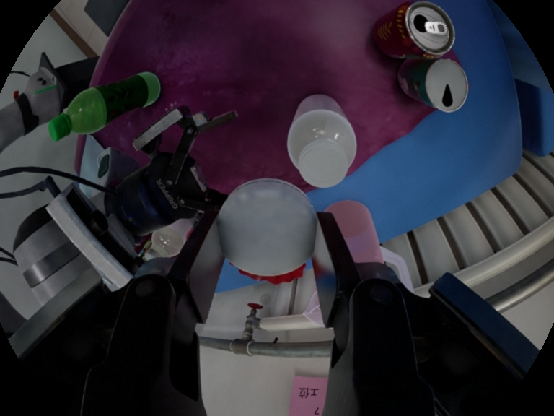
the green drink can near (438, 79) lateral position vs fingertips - Right by 17.8 centimetres
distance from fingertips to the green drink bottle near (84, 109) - 27.7 centimetres
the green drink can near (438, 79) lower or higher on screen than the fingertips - Higher
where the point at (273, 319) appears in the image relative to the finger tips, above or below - Below
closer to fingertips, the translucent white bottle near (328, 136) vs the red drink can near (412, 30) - The translucent white bottle
